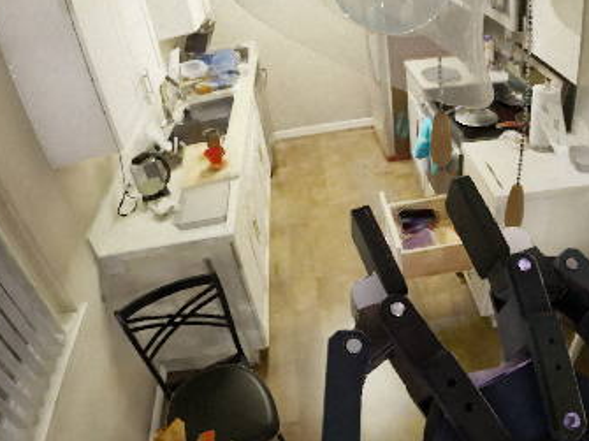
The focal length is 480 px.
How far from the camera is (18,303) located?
1477 mm

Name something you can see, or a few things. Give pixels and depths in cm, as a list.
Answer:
- black chair (203, 403): 181.2 cm

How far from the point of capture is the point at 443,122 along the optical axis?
32.3 cm

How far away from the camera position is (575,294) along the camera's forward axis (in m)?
0.163

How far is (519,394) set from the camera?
133 millimetres

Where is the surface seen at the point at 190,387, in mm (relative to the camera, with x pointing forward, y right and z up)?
(1885, -438, -689)

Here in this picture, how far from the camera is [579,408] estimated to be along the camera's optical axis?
12.1cm

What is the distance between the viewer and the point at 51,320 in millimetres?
1616

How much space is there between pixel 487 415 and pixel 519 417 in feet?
0.048

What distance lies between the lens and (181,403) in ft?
5.995

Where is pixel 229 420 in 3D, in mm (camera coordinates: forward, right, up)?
(1728, -257, -768)

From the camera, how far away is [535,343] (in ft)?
0.445

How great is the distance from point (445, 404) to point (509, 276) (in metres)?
0.053
